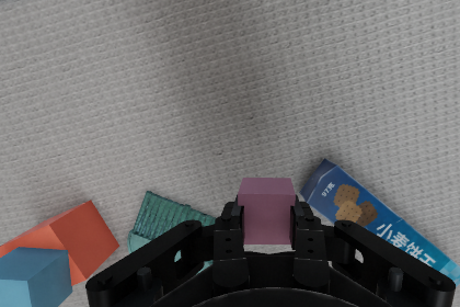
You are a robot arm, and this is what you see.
- How far are the gripper fingertips from the orange cube at pixel (68, 229), in mm?
= 237
